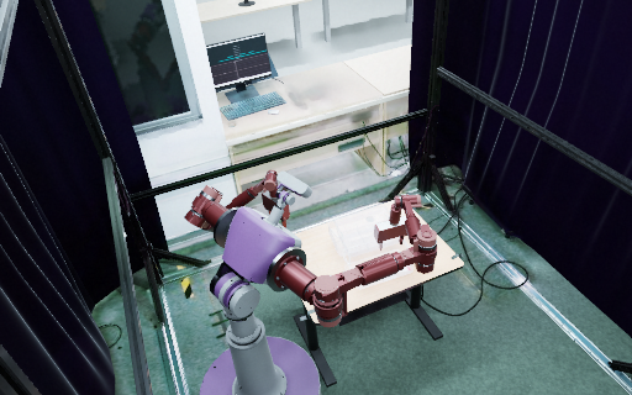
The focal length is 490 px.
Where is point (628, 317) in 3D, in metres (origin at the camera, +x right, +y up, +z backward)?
(1.697, -0.653, -2.658)

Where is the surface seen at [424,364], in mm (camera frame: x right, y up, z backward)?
(582, -901, -2639)

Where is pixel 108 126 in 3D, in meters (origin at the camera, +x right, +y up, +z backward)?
(-1.100, 0.375, -2.591)

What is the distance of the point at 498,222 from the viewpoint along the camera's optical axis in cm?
335.3

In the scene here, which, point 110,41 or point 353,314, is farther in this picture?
point 110,41

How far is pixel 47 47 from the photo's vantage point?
7.391 ft

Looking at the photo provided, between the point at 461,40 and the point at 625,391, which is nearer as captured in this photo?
the point at 625,391

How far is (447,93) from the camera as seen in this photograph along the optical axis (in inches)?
135.46

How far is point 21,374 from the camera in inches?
22.98

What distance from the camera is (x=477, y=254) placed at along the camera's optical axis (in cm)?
323.4

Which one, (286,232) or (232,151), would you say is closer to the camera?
(286,232)

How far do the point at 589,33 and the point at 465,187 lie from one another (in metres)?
1.44

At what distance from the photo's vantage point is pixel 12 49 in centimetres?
216.4

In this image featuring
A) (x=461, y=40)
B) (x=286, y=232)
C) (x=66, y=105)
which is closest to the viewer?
(x=286, y=232)

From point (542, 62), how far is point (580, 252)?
1.12 metres

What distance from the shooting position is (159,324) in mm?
2978

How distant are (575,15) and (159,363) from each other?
2902 millimetres

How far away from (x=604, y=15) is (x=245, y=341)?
2233 mm

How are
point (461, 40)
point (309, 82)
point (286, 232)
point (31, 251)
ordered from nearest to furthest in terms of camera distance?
1. point (286, 232)
2. point (31, 251)
3. point (461, 40)
4. point (309, 82)

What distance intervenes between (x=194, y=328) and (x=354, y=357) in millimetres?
974

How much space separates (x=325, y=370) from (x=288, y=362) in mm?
350

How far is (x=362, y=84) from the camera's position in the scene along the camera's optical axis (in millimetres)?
3669

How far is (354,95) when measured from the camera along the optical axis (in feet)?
11.61
